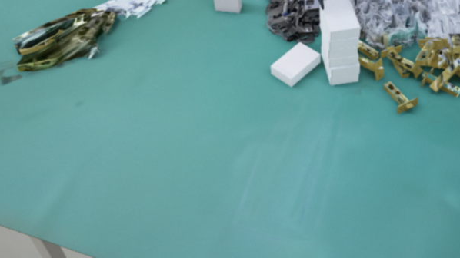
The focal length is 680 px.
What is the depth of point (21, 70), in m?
1.85
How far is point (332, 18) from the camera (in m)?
1.60
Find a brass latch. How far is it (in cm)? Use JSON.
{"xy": [396, 57], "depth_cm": 168.8}
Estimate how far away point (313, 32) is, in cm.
182.8
